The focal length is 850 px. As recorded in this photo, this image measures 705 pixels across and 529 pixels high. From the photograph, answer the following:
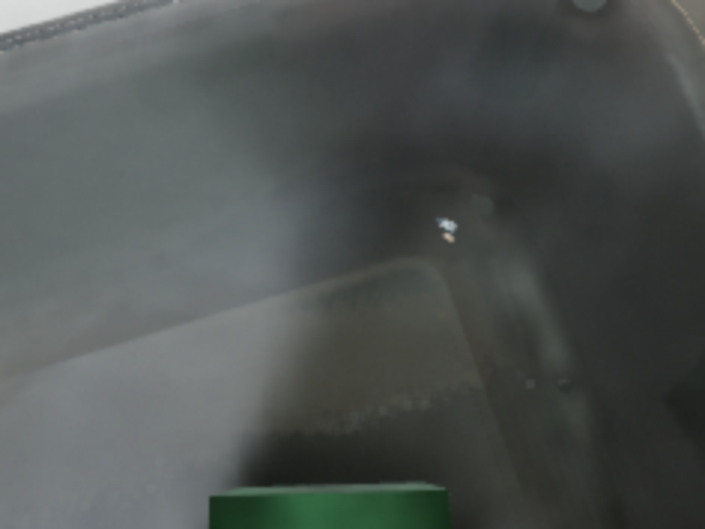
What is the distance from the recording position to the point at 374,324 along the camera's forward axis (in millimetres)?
176

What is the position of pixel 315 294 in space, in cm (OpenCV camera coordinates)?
(-0.8, 0.6, 17.7)

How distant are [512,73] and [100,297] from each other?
0.304 feet

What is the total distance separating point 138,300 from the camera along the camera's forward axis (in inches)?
6.85

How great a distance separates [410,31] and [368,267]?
0.189 feet

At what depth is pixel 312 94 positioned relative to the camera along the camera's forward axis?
14.2 cm

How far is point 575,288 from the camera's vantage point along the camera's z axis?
0.515ft

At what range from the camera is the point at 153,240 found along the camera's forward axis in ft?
0.549

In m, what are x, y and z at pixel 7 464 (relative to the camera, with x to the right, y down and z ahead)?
(-0.069, 0.040, 0.169)

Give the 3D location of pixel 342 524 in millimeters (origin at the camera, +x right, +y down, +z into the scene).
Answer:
(-2, 39, 131)

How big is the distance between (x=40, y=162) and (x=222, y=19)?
4.0 cm

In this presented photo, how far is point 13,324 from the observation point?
0.561ft

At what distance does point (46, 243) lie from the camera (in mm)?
157

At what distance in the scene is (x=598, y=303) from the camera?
0.151m

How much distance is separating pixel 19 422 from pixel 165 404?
3.0 centimetres

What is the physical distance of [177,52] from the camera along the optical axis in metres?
0.124
